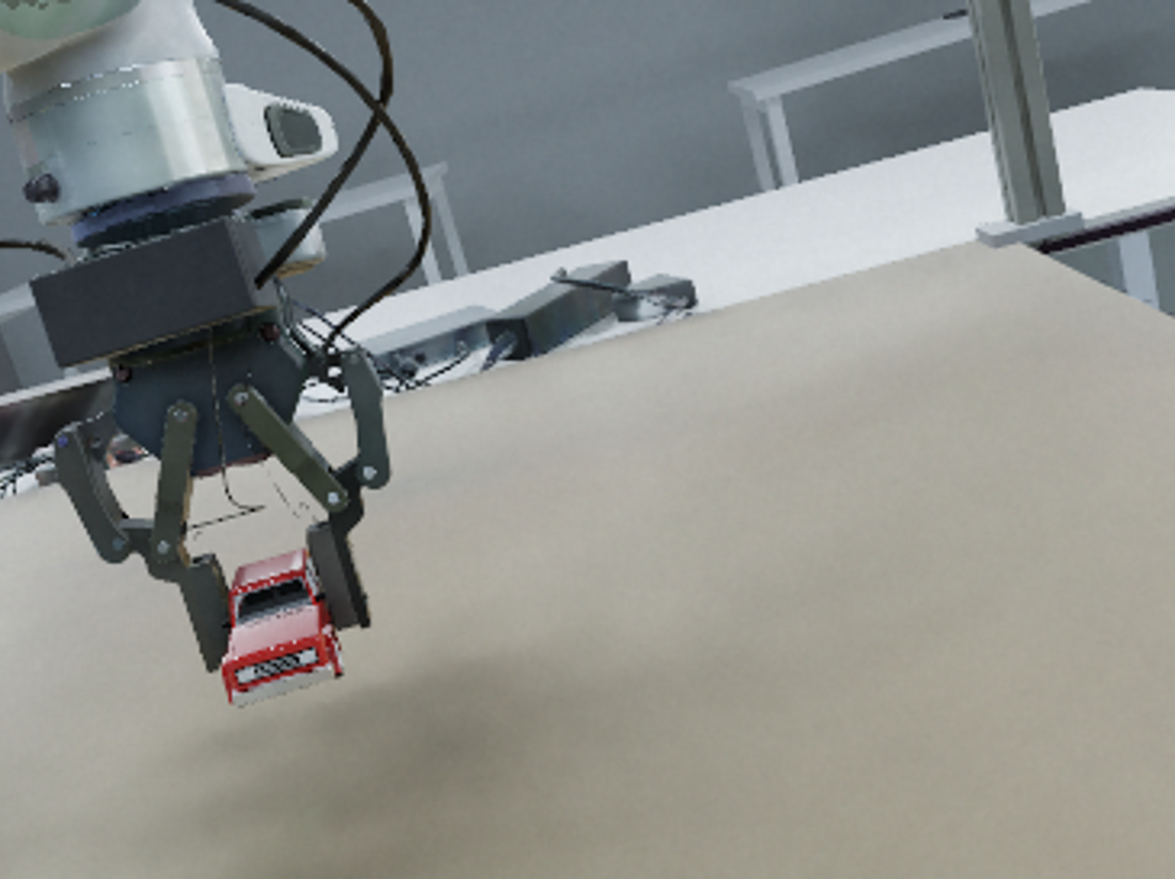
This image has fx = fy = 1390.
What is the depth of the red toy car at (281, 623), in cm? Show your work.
True size ~ 4.1 cm
Opposite edges: (229, 639), (325, 611)
Size in the image = sqrt((325 - 229)**2 + (639 - 611)**2) = 100 px
Distance from the camera = focal length * true size / size in the image = 1390 * 4.1 / 100 = 57.0 cm
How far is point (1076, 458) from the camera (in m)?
0.688
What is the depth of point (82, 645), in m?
0.853
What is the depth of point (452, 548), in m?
0.828
